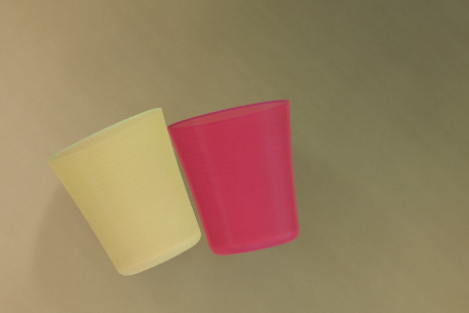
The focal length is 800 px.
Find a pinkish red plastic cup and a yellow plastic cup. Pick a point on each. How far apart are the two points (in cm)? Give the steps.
Pinkish red plastic cup: at (210, 153), depth ≈ 44.5 cm
Yellow plastic cup: at (116, 165), depth ≈ 43.7 cm
Gap in the image plane ≈ 5.3 cm
Depth gap = 44.5 - 43.7 = 0.8 cm
Straight-line distance = sqrt(gap in the image plane^2 + depth gap^2) = sqrt(5.3^2 + 0.8^2) = 5.4 cm
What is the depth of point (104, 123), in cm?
51.0
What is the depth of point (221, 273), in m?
0.495
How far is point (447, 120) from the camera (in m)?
0.516
